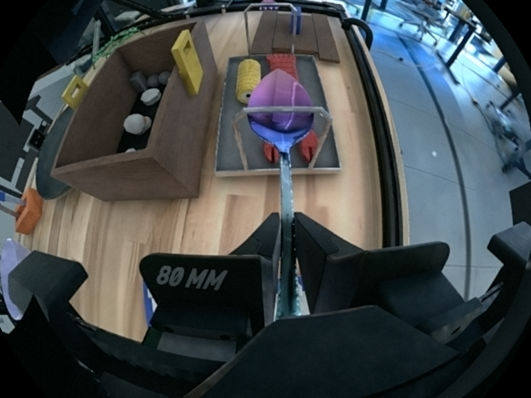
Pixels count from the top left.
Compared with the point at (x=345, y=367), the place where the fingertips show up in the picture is higher.
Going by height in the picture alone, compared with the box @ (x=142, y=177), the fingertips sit lower.
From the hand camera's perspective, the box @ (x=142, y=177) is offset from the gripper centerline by 10 mm up.
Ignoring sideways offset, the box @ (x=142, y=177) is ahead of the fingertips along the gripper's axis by 59 mm.
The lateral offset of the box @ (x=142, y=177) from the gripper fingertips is 125 mm left.
